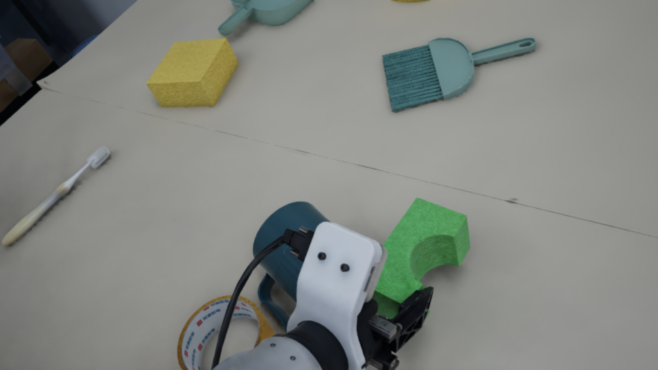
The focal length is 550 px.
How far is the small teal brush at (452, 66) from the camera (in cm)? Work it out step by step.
True size ≈ 19.1 cm
Endpoints: (386, 81), (535, 48)
Size in pixels = √((535 − 386)² + (81 − 48)²) = 153 px
Distance from the camera = focal length × true size / size in pixels = 550 × 19.1 / 153 = 68.7 cm
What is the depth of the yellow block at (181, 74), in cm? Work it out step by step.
True size ≈ 12.7 cm
Endpoints: (149, 77), (234, 70)
Size in pixels = √((234 − 149)² + (77 − 70)²) = 85 px
Distance from the camera = focal length × true size / size in pixels = 550 × 12.7 / 85 = 82.2 cm
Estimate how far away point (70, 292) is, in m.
0.66
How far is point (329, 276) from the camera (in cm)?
36.6
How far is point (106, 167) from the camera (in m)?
0.80
